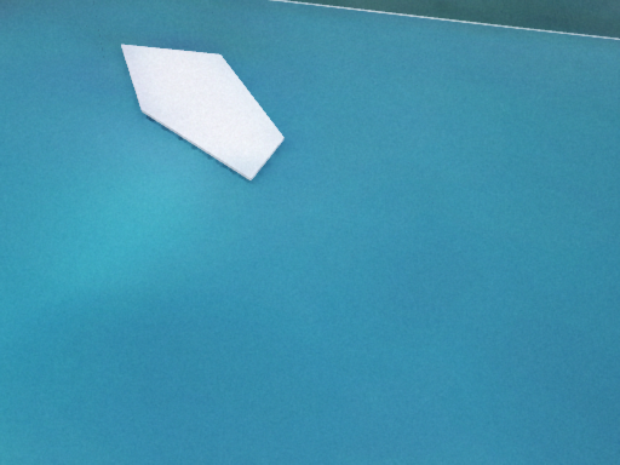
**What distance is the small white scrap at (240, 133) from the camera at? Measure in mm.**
202 millimetres.

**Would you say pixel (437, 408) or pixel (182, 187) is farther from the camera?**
Pixel (182, 187).

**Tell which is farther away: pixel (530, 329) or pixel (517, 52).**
Pixel (517, 52).

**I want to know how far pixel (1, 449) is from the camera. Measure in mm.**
126 millimetres.

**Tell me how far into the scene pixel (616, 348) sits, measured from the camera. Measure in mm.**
158 millimetres.

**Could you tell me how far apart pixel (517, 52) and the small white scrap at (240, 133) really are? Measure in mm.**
124 millimetres.

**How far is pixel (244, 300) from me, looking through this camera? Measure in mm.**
158 millimetres.

